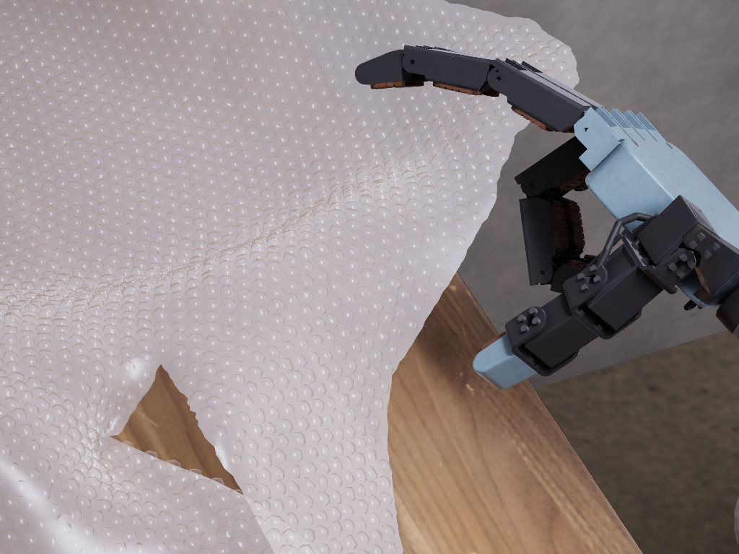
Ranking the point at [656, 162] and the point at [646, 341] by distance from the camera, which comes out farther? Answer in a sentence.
Of the point at [656, 162] and the point at [646, 341], the camera is farther from the point at [646, 341].
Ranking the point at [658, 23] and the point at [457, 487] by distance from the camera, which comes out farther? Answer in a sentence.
Of the point at [658, 23] and the point at [457, 487], the camera is farther from the point at [658, 23].
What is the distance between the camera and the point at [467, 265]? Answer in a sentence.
The range from the camera to the point at [467, 265] is 2.61m.
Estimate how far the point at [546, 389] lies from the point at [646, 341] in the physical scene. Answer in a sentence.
The 3D distance between the point at [646, 341] and the point at [546, 389] comes to 0.12m.
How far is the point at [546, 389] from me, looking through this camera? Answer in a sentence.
The estimated depth of the point at [546, 389] from the camera is 2.80m.
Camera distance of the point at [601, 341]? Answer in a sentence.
In this image, the depth of the point at [601, 341] is roughly 2.80m.
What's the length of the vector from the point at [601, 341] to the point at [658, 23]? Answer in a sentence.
distance from the point at [601, 341] to the point at [658, 23] is roughly 0.41m
